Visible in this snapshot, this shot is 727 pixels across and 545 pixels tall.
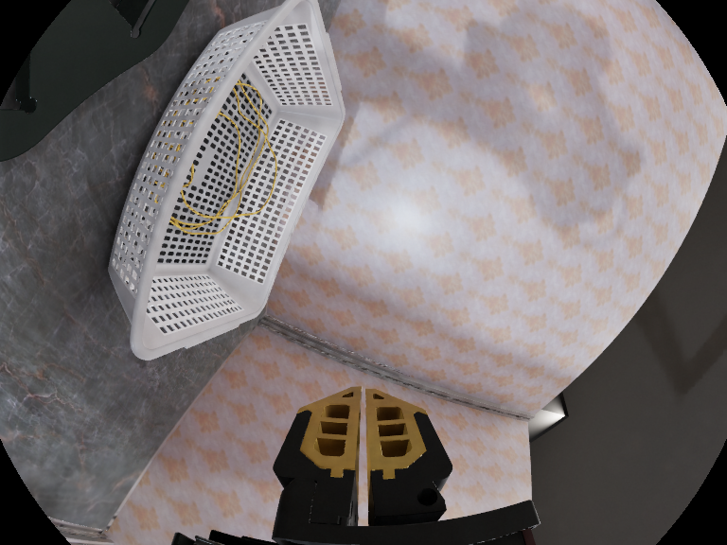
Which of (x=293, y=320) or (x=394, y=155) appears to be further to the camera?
(x=293, y=320)

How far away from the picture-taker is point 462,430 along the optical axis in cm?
67.4

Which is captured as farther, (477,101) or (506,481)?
(506,481)

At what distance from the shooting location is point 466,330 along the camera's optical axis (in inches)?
24.56

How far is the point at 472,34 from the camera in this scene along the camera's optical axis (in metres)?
0.32

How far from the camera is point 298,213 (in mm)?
399

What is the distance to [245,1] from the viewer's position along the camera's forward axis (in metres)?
0.18

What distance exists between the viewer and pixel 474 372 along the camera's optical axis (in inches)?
27.16

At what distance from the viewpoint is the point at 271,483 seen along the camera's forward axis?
1.419 feet

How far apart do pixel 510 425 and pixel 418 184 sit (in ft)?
2.65

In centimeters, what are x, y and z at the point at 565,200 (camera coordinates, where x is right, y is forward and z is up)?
(39.1, 42.1, 14.0)

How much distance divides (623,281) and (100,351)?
948mm

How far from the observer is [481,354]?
0.65 metres

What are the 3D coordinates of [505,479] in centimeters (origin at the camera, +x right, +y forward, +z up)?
(39.9, 55.0, -58.3)

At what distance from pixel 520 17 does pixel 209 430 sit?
1.03 metres

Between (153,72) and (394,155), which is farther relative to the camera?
(394,155)

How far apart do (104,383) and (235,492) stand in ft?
1.20
